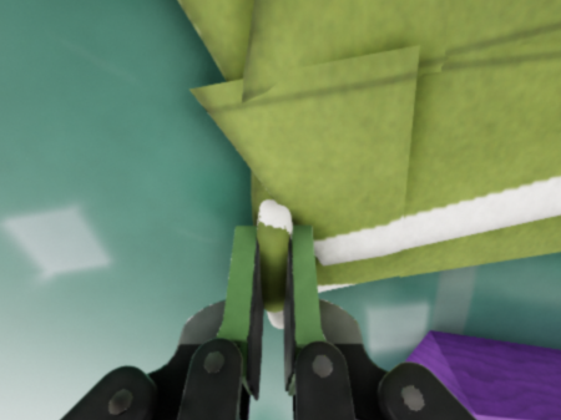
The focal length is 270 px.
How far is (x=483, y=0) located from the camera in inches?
2.41

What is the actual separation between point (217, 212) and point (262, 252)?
0.097 feet

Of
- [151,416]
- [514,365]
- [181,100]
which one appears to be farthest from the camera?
[514,365]

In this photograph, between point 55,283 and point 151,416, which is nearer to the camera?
point 151,416

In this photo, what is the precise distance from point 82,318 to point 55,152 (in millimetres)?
88

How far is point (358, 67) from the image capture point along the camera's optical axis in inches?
2.56

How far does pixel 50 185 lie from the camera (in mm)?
99

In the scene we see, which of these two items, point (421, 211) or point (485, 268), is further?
point (485, 268)

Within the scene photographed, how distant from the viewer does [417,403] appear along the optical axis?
2.12 inches

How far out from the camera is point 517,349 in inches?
5.59

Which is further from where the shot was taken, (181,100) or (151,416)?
(181,100)

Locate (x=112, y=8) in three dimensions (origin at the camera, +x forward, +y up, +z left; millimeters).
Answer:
(73, 54, 44)

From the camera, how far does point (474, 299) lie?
13.0 centimetres

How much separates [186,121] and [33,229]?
0.080m

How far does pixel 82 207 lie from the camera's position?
0.339 ft

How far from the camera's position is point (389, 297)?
0.421ft

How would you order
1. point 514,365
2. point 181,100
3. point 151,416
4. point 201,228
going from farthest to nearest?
point 514,365
point 201,228
point 181,100
point 151,416

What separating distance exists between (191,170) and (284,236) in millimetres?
41

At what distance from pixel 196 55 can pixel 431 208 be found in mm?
87

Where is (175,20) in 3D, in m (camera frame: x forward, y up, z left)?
(0.074, 0.051, 0.029)

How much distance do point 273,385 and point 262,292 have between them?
11.6 cm

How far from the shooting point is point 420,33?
0.064 metres

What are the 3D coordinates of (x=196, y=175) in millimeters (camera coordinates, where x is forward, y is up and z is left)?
(97, 12, 30)
